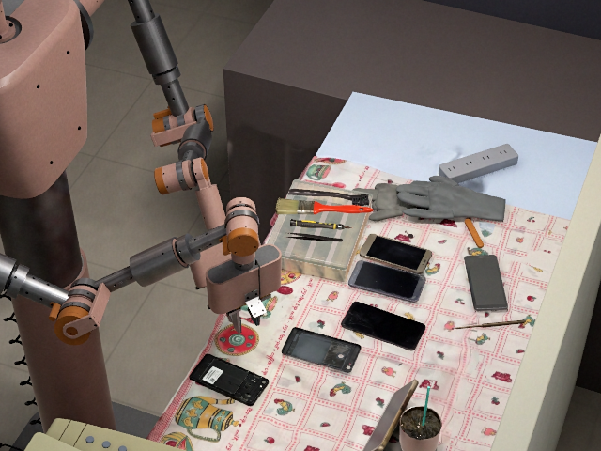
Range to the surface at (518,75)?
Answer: 319 cm
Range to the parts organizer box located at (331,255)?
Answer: 266 cm
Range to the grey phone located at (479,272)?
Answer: 268 cm
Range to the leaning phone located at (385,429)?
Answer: 232 cm
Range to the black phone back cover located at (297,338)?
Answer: 256 cm
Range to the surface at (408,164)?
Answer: 295 cm
